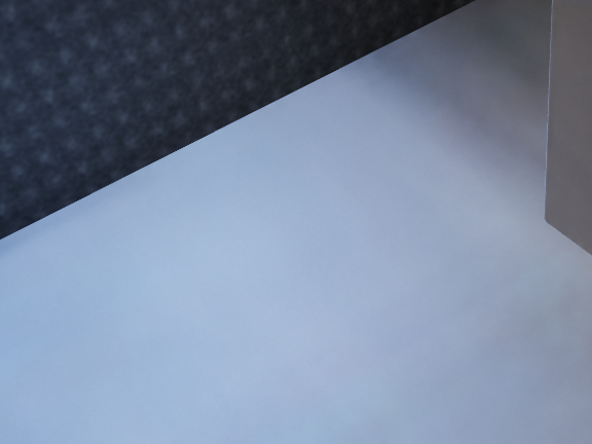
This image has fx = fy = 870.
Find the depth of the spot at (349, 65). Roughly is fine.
88 cm

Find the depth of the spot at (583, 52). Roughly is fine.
12 cm

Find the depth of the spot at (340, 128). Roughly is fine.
80 cm

